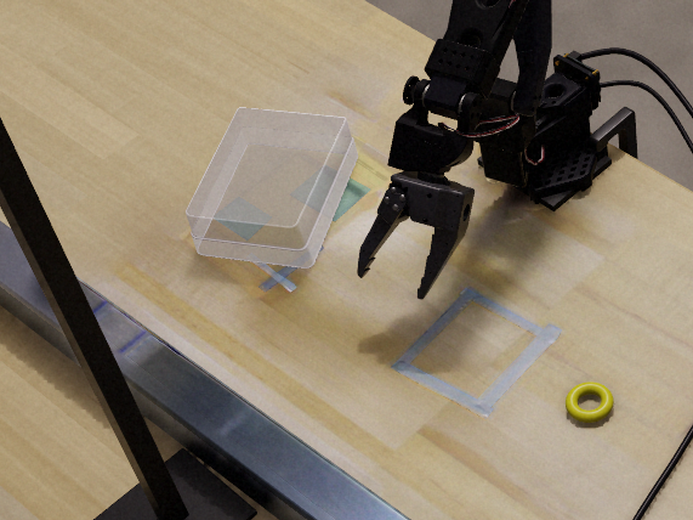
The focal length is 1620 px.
To pick up the translucent plastic bin located at 299,187, how wide is it across, in meters?
0.12 metres or so.

please estimate depth for the yellow ring
Answer in meters.
1.33 metres.

What's the depth of the black cable located at 645,503 in this frame, in meters?
Its depth is about 1.28 metres.

What is the direct line distance between the yellow ring located at 600,411 and the black cable located at 645,503, in meters?
Close to 0.10 metres.

